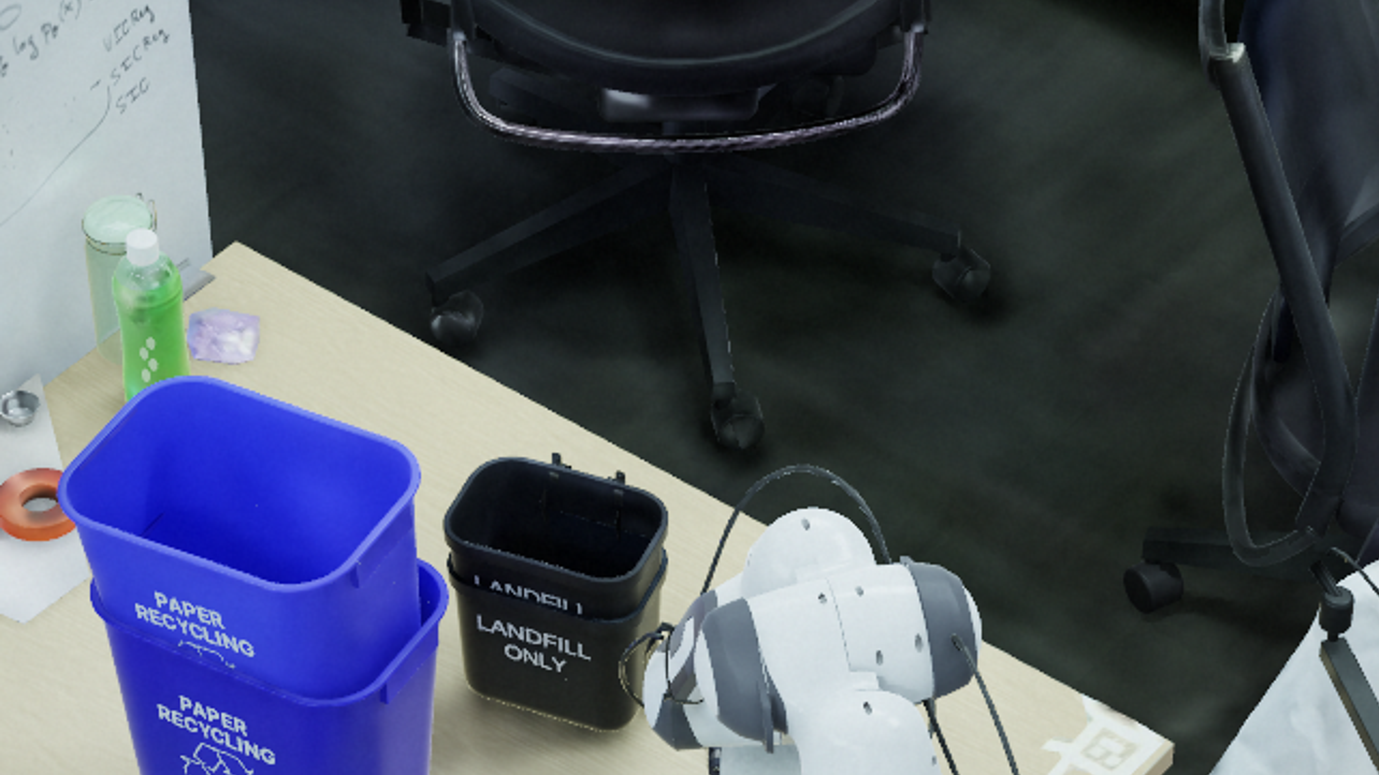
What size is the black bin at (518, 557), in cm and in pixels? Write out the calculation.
Real size ≈ 19.9 cm
Edge pixels: (454, 500), (661, 560)
Apparent size = √((661 - 454)² + (560 - 500)²) = 216 px
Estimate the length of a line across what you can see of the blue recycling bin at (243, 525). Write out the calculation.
Real size ≈ 31.5 cm
Edge pixels: (75, 457), (418, 597)
Apparent size = √((418 - 75)² + (597 - 457)²) = 370 px
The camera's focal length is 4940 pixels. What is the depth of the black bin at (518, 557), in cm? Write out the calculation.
Depth = focal length × real size / apparent size = 4940 × 19.9 / 216 = 455.1 cm
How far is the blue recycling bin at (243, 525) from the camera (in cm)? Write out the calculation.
Depth = focal length × real size / apparent size = 4940 × 31.5 / 370 = 420.6 cm
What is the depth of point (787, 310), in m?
6.136
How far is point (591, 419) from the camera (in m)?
5.985
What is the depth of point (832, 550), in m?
3.819
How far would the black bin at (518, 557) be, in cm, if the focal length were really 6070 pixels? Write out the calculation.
Depth = focal length × real size / apparent size = 6070 × 19.9 / 216 = 559.2 cm
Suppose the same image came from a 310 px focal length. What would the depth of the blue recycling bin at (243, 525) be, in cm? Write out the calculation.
Depth = focal length × real size / apparent size = 310 × 31.5 / 370 = 26.4 cm
